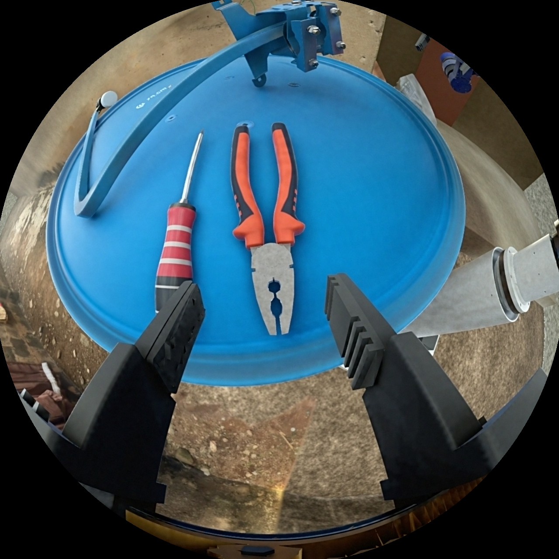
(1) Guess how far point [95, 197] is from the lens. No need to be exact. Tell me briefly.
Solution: Around 0.12 metres.
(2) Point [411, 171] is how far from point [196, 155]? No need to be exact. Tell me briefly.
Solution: 0.23 metres
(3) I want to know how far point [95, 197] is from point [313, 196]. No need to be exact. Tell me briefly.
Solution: Close to 0.22 metres.
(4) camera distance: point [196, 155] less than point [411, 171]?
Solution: yes
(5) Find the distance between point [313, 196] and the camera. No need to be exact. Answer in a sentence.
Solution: I'd estimate 0.15 metres.
